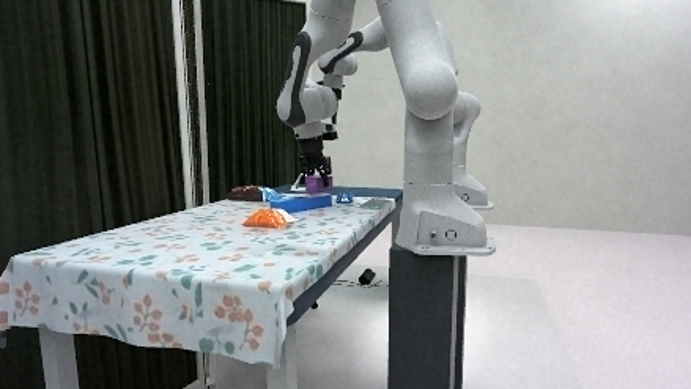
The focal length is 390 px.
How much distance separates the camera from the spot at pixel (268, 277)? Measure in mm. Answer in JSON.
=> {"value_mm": 690}
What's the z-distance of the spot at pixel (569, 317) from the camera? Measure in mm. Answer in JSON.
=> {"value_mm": 2044}
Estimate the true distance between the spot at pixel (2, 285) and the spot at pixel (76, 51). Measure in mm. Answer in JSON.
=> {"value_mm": 597}
